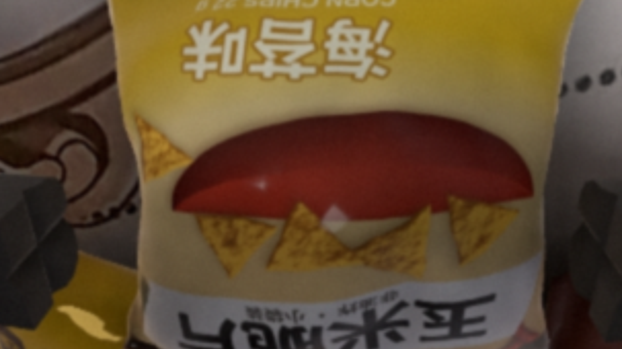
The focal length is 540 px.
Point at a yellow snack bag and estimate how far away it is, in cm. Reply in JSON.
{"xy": [280, 175], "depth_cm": 6.8}
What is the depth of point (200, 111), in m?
0.07
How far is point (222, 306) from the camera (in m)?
0.07
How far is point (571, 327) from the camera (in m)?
0.10
